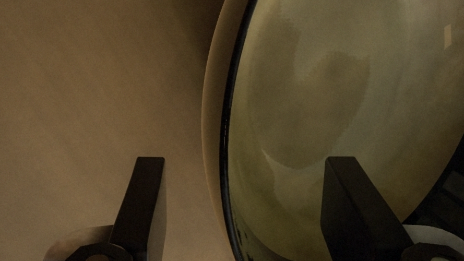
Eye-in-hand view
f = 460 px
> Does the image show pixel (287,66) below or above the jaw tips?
above
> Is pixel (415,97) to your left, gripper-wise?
no
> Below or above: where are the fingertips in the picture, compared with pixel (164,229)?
above
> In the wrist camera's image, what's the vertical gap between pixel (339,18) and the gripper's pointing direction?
up: 1.2 inches
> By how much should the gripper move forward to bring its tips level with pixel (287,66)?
around 3.2 inches
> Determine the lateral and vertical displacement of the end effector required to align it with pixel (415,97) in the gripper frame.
right: 4.0 inches, down: 0.7 inches
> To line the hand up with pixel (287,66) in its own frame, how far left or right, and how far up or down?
right: 1.0 inches, up: 0.4 inches
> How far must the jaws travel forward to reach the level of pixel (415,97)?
around 4.9 inches
